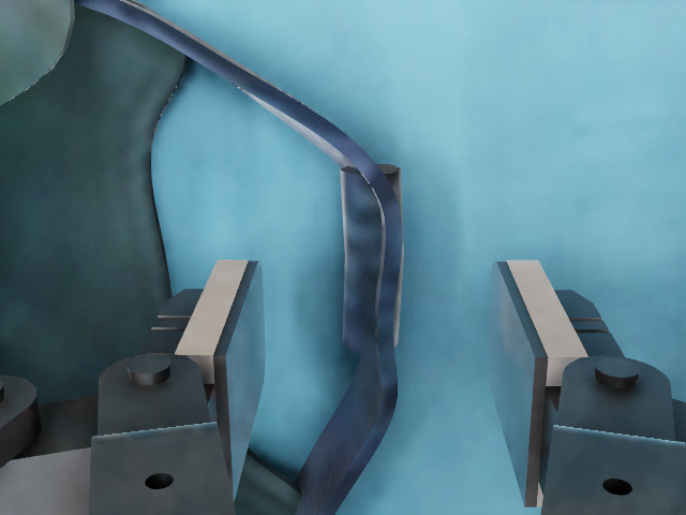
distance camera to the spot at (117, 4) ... 141 mm
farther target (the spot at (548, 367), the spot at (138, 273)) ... the spot at (138, 273)
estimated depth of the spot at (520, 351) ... 129 mm
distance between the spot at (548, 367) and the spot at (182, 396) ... 45 mm
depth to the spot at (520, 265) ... 148 mm
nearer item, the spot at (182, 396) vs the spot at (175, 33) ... the spot at (182, 396)
